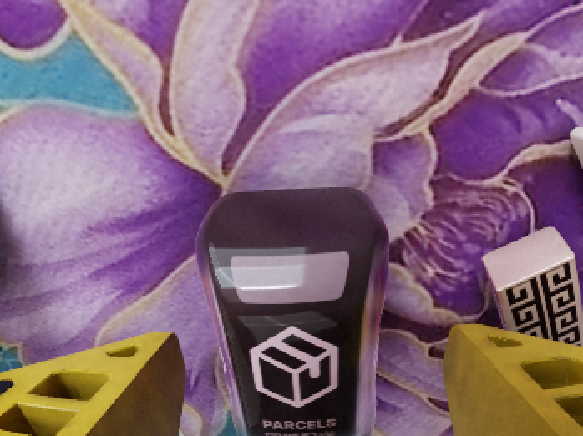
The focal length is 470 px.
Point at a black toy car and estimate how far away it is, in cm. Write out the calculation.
Location: (298, 395)
Edges: (212, 319), (380, 319)
Span in pixels = 380 − 212 = 168 px
Real span ≈ 3.0 cm
Distance from the camera = focal length × real span ÷ span in pixels = 470 × 3.0 ÷ 168 = 8.4 cm
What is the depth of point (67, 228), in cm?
9.5
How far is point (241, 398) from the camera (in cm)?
8.0
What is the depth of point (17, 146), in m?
0.085
